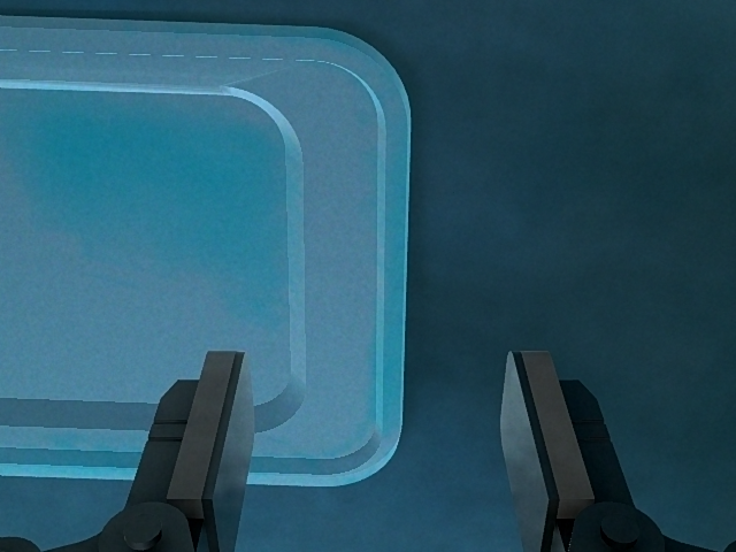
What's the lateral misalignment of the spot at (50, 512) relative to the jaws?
Left: 9.0 cm.
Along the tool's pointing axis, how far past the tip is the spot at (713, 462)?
Around 4.8 cm.
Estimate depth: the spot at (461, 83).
Around 17.4 cm.
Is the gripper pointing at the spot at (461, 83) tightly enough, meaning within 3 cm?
No.
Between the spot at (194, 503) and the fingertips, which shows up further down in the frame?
The spot at (194, 503).
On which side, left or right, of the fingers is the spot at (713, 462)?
Right.
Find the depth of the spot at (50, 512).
Around 24.0 cm.
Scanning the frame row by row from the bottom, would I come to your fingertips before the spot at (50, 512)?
No.
